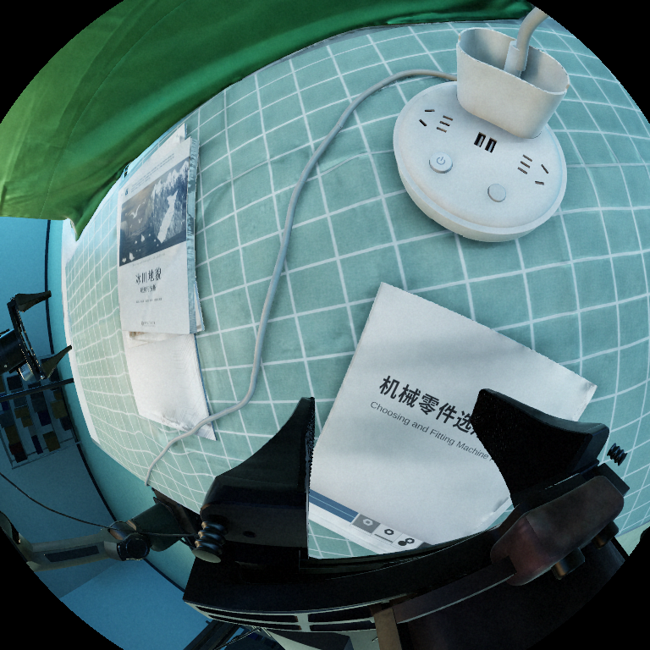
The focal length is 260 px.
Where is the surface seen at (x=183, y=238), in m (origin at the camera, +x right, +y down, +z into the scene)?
(-0.156, -0.096, 0.251)

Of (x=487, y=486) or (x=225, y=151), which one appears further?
(x=225, y=151)

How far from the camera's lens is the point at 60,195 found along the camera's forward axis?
0.315 meters

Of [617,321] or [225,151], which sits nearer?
[617,321]

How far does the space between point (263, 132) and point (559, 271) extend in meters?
0.300

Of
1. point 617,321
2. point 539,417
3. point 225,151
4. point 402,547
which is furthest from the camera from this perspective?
point 225,151

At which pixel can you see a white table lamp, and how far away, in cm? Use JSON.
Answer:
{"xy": [450, 151], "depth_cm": 13.6}

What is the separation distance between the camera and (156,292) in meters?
0.281

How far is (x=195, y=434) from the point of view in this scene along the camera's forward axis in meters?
0.305

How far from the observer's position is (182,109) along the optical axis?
0.242 meters

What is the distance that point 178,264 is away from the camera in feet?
0.847

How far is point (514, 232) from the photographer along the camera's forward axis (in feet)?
0.434

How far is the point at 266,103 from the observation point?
8.40 inches

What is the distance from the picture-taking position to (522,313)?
15.8 centimetres

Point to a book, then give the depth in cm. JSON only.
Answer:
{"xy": [160, 238], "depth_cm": 26.9}

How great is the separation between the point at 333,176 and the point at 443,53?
0.186m

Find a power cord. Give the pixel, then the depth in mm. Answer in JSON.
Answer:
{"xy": [288, 232], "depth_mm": 217}

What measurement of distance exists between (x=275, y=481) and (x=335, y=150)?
0.238m

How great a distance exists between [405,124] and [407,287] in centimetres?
12.3

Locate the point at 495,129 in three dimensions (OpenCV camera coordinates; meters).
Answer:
(0.118, -0.135, 0.120)
